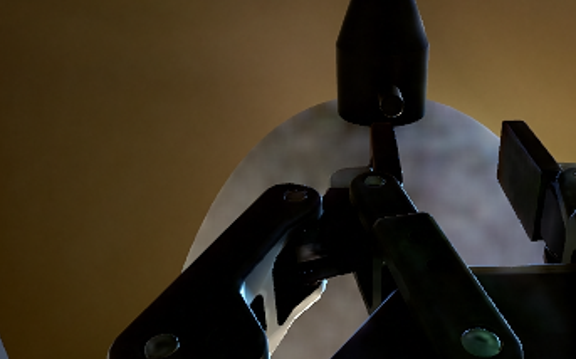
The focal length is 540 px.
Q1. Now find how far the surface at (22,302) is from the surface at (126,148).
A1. 263 mm

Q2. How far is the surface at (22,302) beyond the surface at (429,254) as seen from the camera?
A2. 690 mm

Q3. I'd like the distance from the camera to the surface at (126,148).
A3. 711 mm

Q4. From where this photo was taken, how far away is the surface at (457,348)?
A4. 73 mm

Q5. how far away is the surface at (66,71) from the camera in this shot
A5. 658 mm

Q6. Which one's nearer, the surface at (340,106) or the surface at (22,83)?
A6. the surface at (340,106)

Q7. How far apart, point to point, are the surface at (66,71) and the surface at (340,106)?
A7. 485 mm

